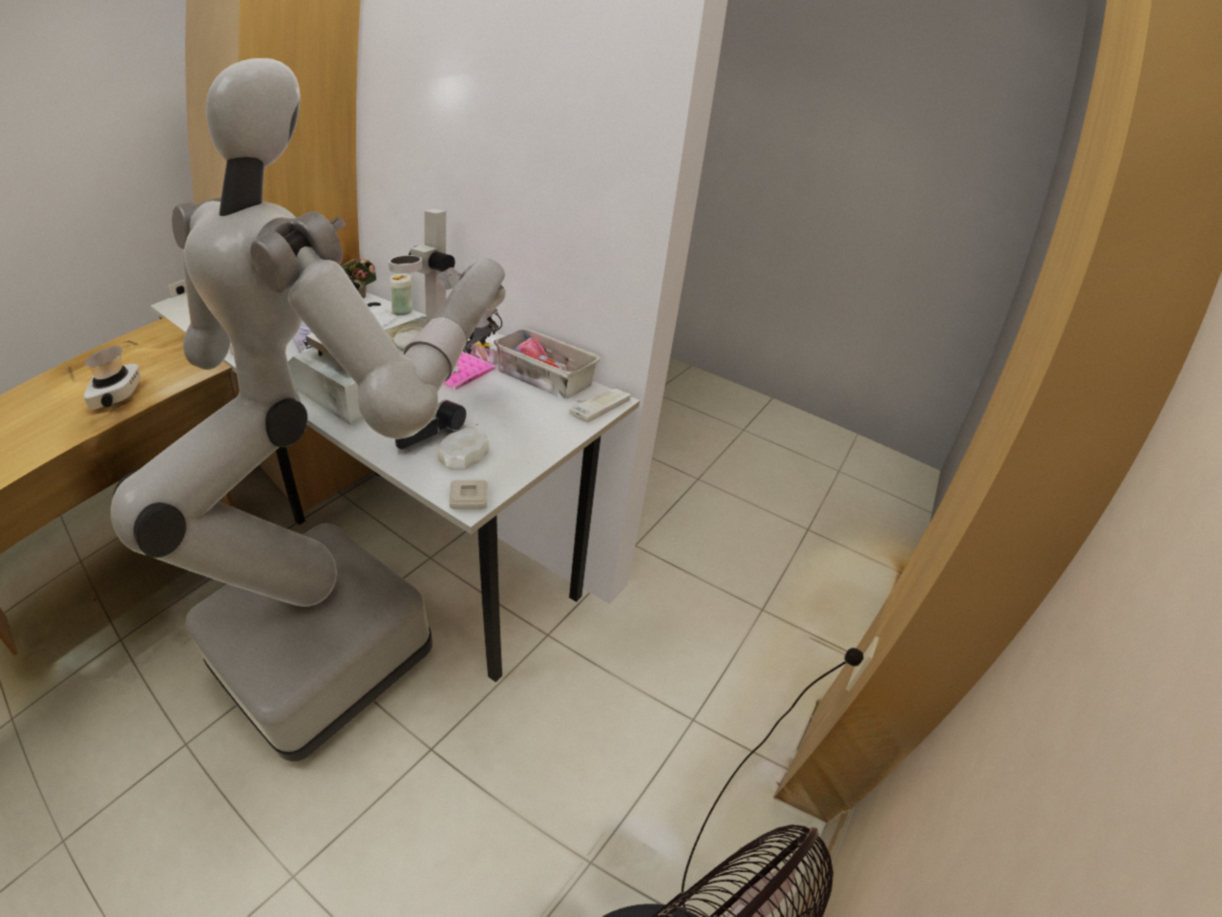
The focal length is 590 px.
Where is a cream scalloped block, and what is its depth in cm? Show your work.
Pixel: (457, 456)
Edge pixels: (439, 461), (487, 436)
Apparent span = sqrt((487 - 439)^2 + (461 - 436)^2) = 54 px
True span: about 11.1 cm
Distance = focal length * true span / apparent span = 590 * 11.1 / 54 = 121.3 cm
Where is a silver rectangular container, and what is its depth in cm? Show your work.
Pixel: (553, 349)
Edge pixels: (494, 344), (592, 381)
Apparent span = sqrt((592 - 494)^2 + (381 - 344)^2) = 105 px
True span: about 26.3 cm
Distance = focal length * true span / apparent span = 590 * 26.3 / 105 = 147.8 cm
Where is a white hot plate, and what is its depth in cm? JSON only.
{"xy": [94, 394], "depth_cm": 112.3}
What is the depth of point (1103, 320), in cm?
56.0
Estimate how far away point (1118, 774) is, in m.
0.360
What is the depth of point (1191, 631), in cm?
34.6
